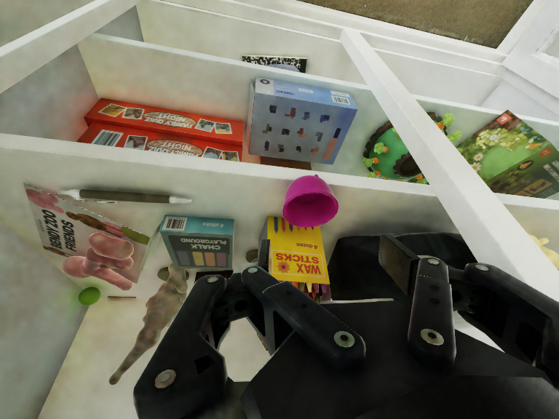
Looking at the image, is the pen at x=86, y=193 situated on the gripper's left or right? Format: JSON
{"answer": "left"}

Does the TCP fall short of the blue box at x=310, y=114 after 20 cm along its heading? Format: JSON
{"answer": true}

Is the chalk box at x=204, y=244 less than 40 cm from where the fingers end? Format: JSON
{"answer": true}

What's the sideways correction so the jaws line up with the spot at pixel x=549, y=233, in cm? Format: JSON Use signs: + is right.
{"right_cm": 38.8}

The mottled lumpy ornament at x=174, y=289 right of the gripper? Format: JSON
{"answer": false}

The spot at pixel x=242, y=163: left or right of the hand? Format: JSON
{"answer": "left"}

